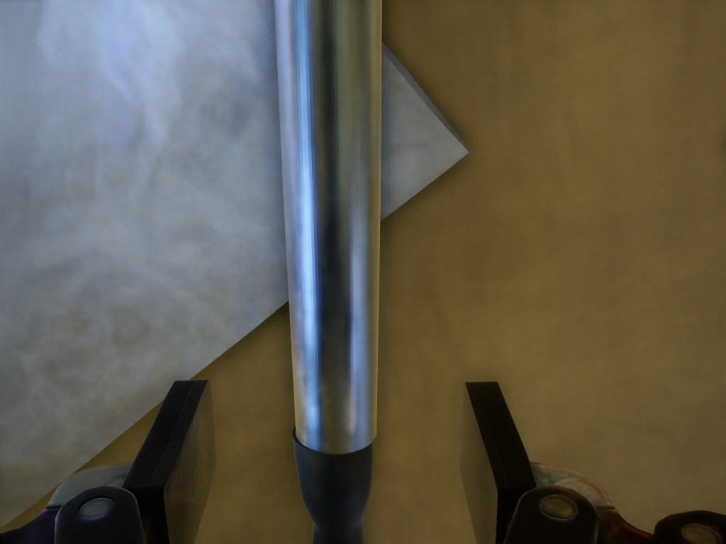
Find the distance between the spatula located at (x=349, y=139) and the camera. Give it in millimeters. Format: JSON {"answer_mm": 145}
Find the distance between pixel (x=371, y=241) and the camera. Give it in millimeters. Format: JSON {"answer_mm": 155}
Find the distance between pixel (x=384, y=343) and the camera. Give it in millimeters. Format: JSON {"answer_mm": 188}
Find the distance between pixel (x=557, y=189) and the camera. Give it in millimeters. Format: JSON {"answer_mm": 175}
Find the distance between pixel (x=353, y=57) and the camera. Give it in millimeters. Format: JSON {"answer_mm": 141}
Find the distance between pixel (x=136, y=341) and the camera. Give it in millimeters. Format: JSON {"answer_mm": 186}
